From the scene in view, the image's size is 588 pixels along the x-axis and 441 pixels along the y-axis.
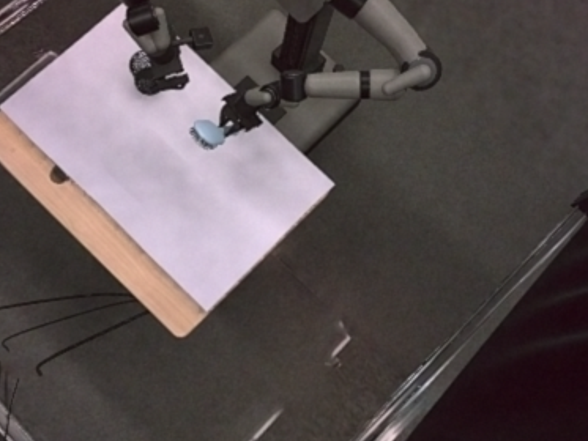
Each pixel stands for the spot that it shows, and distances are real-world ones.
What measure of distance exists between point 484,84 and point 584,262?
0.91 m

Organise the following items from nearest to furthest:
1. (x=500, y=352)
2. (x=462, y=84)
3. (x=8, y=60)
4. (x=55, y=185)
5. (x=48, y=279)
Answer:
(x=55, y=185) < (x=500, y=352) < (x=48, y=279) < (x=8, y=60) < (x=462, y=84)

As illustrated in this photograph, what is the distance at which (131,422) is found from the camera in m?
2.15

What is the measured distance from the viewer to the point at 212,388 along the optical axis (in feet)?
7.26

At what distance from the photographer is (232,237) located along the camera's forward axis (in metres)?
1.71

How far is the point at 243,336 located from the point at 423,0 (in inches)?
62.46

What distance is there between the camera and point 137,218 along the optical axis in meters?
1.69

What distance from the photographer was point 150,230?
168.3 cm

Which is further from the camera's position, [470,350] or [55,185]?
[470,350]

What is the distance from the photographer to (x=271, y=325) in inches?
90.20

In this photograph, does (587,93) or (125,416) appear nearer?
(125,416)

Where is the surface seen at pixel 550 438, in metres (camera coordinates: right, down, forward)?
(0.586, 0.499, 1.437)

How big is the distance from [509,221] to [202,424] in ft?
4.61

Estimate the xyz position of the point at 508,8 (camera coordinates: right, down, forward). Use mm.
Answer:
(915, -905, 2740)

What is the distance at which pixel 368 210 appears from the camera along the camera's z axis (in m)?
2.44

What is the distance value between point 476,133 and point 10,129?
68.67 inches

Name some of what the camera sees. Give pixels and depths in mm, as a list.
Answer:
- light blue hairbrush [216,134]: 1520 mm

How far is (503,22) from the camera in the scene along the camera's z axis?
2721mm
